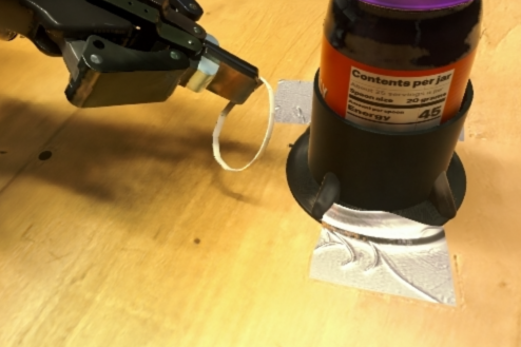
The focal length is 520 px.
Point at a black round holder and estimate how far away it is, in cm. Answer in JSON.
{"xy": [383, 175], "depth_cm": 26.3}
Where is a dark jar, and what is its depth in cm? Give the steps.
Pixel: (404, 59)
Opposite edges: (320, 55), (472, 65)
Apparent span = sqrt((472 - 320)**2 + (65 - 55)**2) = 152 px
Physical span ~ 6.7 cm
Depth = focal length * physical span / apparent span = 520 * 6.7 / 152 = 22.9 cm
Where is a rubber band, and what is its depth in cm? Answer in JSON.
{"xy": [268, 134], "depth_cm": 28.2}
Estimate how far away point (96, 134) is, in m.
0.37
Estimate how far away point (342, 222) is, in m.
0.28
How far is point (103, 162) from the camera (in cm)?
34.8
